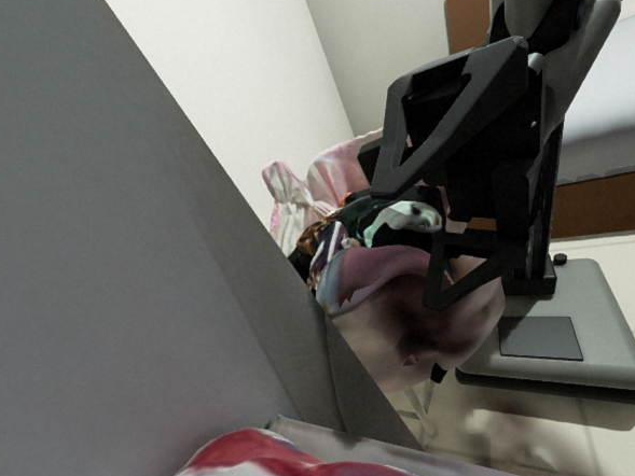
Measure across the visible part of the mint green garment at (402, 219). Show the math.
True span ≈ 15.5 cm
Edge pixels: (366, 228), (437, 212)
Span in the image = √((437 - 366)² + (228 - 212)²) = 73 px
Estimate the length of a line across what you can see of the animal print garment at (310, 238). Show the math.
True span ≈ 10.6 cm
Edge pixels: (302, 253), (321, 220)
Span in the image = √((321 - 302)² + (253 - 220)²) = 38 px
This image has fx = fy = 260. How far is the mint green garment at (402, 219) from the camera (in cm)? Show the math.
Depth = focal length × true span / span in the image = 260 × 15.5 / 73 = 55.2 cm
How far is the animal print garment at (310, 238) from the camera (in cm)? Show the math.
Depth = focal length × true span / span in the image = 260 × 10.6 / 38 = 72.5 cm
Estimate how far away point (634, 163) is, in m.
0.97
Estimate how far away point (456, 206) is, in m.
0.22
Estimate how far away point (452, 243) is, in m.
0.20
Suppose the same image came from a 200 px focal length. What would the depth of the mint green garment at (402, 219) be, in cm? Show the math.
Depth = focal length × true span / span in the image = 200 × 15.5 / 73 = 42.5 cm
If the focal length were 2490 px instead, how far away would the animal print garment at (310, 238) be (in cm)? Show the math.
Depth = focal length × true span / span in the image = 2490 × 10.6 / 38 = 694.6 cm
